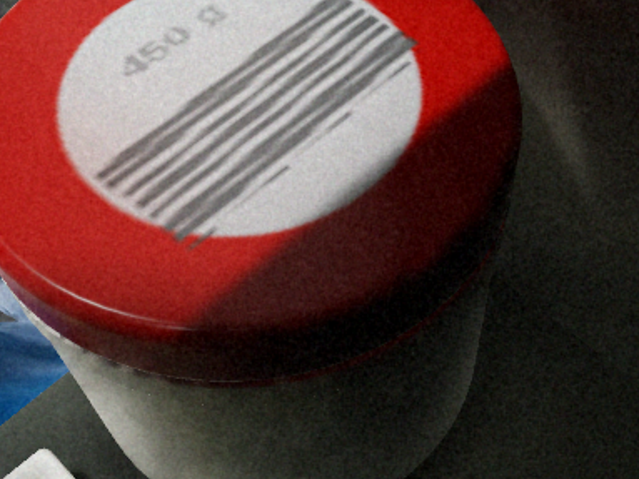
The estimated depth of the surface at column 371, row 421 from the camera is 17.6 centimeters.
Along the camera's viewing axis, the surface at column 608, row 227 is 19.8 centimeters out.
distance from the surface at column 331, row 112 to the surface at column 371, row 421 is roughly 5.7 centimeters
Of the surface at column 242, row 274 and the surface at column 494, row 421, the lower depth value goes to the surface at column 242, row 274.
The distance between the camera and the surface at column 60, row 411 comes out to 23.6 centimeters.
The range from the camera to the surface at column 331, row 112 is 16.1 centimeters.
